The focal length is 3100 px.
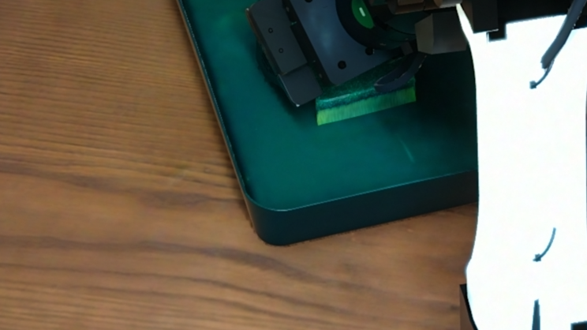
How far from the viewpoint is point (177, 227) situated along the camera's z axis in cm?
188.6

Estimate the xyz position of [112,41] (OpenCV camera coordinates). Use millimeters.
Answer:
(-116, -79, 1995)

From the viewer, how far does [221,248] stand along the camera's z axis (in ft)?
6.147

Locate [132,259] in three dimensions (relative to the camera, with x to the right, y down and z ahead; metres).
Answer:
(-0.097, 0.057, 1.870)

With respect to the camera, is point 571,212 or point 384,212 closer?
point 571,212

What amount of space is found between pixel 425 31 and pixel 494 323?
26.0 centimetres

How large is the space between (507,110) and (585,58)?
0.149ft

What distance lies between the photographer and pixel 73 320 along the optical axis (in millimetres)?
1839

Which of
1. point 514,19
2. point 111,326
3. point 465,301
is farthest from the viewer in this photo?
point 111,326

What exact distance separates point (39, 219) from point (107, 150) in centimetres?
6.8

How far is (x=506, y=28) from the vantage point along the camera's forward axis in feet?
4.831

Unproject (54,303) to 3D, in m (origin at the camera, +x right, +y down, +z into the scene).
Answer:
(-0.142, 0.082, 1.849)

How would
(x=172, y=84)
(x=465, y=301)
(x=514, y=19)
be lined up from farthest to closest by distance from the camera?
(x=172, y=84)
(x=465, y=301)
(x=514, y=19)

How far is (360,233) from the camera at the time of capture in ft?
6.159

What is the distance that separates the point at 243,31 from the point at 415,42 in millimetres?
171

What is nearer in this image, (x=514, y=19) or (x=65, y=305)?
(x=514, y=19)

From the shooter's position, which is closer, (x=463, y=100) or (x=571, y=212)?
(x=571, y=212)

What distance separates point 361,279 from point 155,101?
198mm

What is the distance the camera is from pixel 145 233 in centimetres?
188.4

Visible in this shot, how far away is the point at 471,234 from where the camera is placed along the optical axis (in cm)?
187.4

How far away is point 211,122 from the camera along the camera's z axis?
1944 mm

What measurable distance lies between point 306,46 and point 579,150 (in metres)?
0.373

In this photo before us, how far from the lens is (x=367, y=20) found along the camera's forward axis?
182.7 cm
